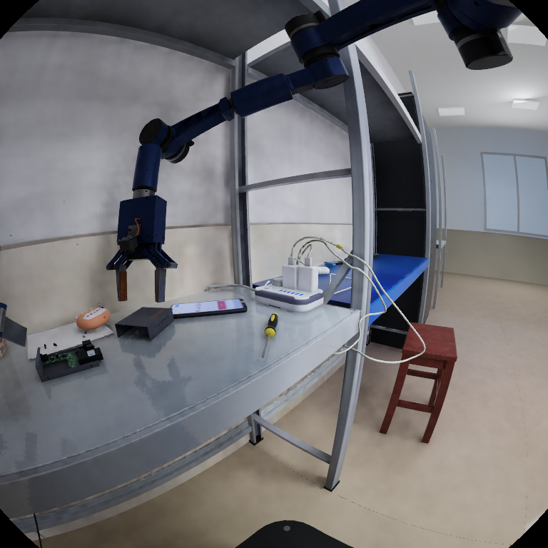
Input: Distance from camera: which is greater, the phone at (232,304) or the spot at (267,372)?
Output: the phone at (232,304)
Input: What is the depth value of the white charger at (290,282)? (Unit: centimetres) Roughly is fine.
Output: approx. 55 cm
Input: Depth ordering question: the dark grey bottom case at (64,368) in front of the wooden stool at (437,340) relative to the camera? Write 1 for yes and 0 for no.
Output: 1
